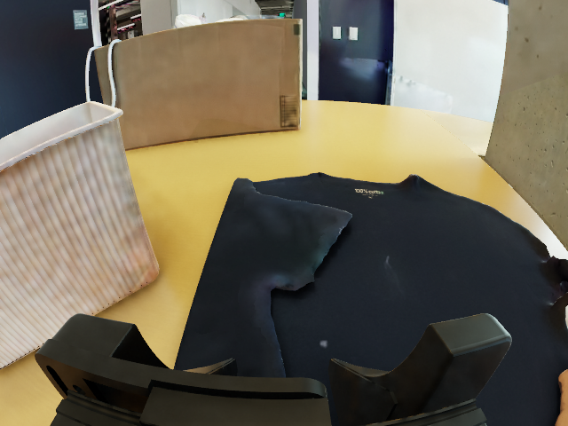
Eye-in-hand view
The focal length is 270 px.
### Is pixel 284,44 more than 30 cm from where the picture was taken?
yep

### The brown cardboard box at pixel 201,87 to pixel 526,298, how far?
roughly 65.7 cm

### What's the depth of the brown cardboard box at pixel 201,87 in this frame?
roughly 53.2 cm

